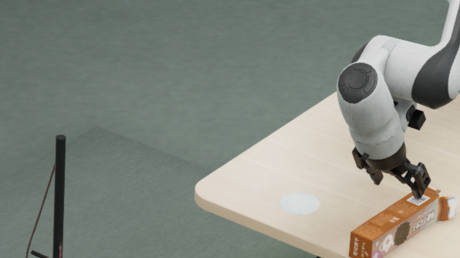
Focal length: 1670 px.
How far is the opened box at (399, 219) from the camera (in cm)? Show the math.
Real size ≈ 7.0 cm
Opposite edges: (390, 205), (410, 238)
Apparent size = sqrt((410 - 390)^2 + (238 - 205)^2) = 39 px
Distance = focal length * real size / apparent size = 1670 * 7.0 / 39 = 299.7 cm
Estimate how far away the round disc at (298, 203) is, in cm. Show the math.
Real size ≈ 7.5 cm
Opposite edges: (280, 203), (320, 203)
Apparent size = 320 - 280 = 40 px
Distance = focal length * real size / apparent size = 1670 * 7.5 / 40 = 313.1 cm
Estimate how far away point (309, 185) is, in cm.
320.9
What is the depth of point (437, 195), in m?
3.104
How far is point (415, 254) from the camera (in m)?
3.020
